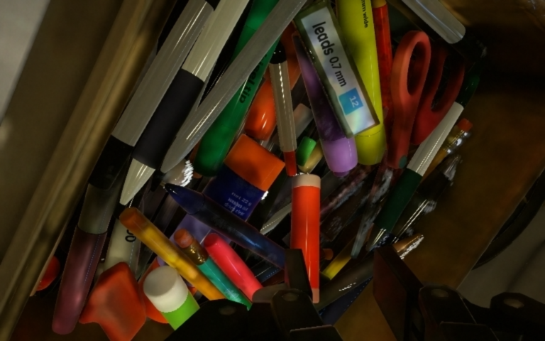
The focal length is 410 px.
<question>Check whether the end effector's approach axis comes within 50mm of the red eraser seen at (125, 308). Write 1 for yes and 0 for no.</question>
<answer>0</answer>
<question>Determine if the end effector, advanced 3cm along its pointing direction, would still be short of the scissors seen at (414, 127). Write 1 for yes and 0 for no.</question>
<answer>1</answer>
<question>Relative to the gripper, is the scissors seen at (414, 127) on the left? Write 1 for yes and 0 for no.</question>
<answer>0</answer>
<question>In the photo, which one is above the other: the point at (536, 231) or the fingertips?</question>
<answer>the point at (536, 231)</answer>
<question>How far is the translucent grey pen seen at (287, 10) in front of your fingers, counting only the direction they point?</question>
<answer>about 0.015m</answer>
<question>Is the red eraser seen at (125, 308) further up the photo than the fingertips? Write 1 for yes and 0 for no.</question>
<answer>0</answer>
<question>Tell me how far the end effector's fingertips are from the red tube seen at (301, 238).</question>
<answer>about 0.050m</answer>
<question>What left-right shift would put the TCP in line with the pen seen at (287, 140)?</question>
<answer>left 0.018m</answer>
